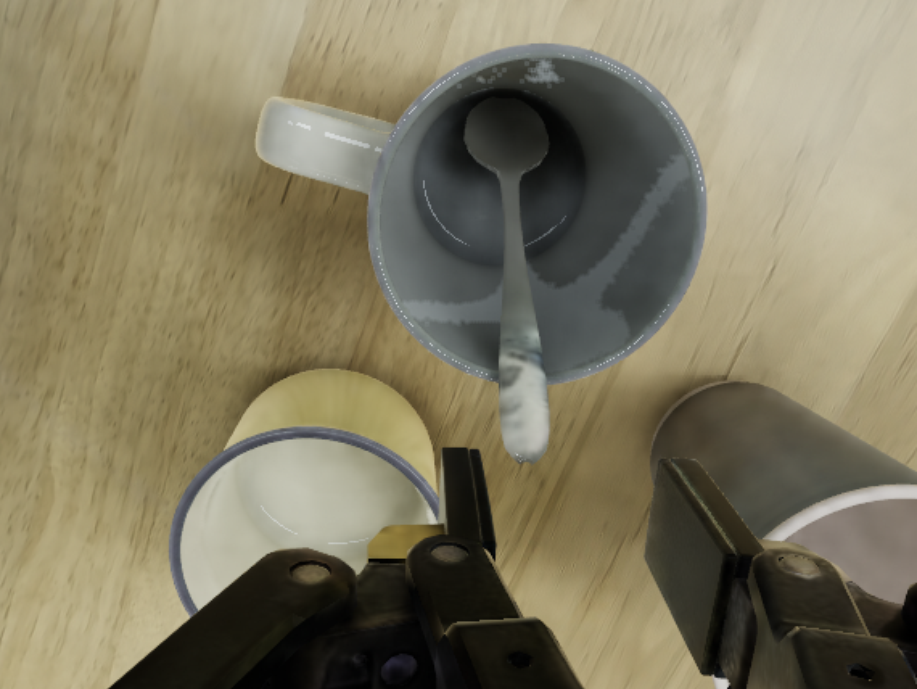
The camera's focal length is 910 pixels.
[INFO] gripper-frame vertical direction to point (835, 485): down
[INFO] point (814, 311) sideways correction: right 132mm
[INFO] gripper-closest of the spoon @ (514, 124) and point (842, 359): the spoon @ (514, 124)
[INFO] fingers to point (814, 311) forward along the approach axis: 201mm
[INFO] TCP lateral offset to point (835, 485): right 88mm
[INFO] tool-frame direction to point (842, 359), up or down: down
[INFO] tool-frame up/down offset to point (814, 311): down 15mm
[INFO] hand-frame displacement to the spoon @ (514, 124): right 7mm / up 57mm / forward 179mm
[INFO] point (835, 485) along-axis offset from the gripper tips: 75mm
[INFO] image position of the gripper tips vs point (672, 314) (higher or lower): lower
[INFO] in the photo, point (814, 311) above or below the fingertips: above
